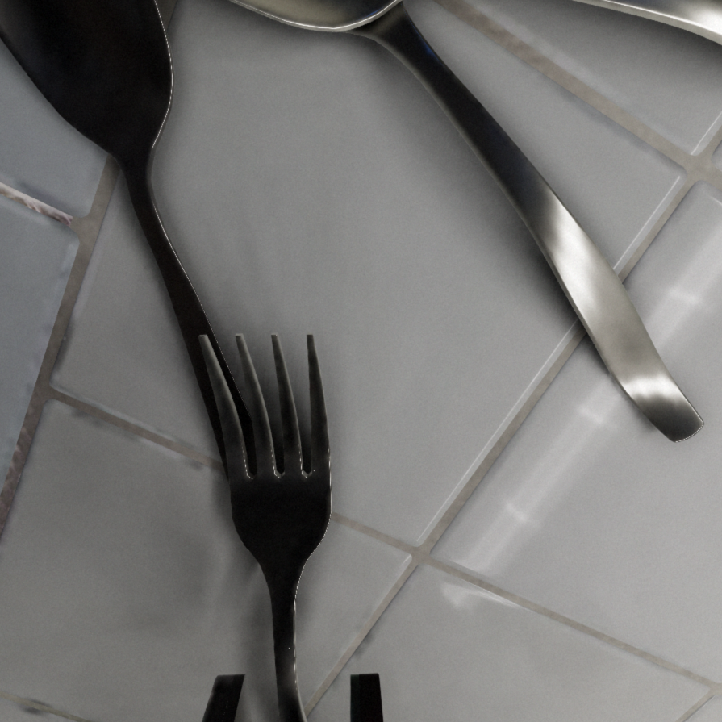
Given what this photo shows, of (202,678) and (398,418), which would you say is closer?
(398,418)

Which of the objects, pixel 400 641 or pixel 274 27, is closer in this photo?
pixel 274 27

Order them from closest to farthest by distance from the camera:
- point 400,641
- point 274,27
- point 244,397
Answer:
point 274,27
point 244,397
point 400,641

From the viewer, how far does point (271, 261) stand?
0.088 metres

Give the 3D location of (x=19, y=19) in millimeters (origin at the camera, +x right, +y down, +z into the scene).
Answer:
(-59, -59, 68)

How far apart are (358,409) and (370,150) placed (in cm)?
5.7

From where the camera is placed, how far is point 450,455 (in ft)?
0.341

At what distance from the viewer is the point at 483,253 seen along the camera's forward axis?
0.089m

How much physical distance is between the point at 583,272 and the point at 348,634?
0.117 m

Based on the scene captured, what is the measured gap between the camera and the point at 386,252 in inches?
3.47

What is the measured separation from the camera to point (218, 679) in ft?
0.304

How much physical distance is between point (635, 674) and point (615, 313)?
120 mm

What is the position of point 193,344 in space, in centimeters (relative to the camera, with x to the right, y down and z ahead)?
(-3.8, -0.4, 8.9)

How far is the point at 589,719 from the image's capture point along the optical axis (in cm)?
13.6

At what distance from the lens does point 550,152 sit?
0.083 metres

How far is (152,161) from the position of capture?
0.251 ft

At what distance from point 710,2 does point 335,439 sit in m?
0.104

